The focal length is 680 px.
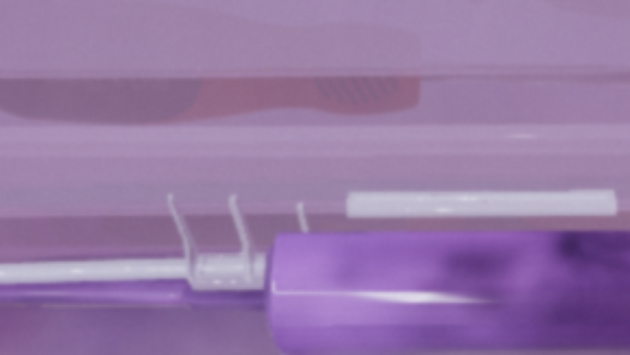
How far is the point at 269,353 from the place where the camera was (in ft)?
0.482

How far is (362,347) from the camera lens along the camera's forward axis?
0.073 meters

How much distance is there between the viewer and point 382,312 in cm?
7.1

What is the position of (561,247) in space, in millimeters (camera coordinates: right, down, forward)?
(26, 7, 68)

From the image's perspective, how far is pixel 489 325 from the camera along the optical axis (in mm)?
68

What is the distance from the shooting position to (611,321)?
0.065 metres

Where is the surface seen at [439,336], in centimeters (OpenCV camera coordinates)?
(1.3, 1.7, 7.0)

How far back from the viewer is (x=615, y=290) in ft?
0.214

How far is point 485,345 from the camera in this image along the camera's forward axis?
0.070 m

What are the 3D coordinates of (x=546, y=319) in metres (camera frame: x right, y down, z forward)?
(0.024, 0.015, 0.067)

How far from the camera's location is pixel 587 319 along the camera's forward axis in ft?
0.216

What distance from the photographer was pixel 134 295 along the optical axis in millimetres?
116
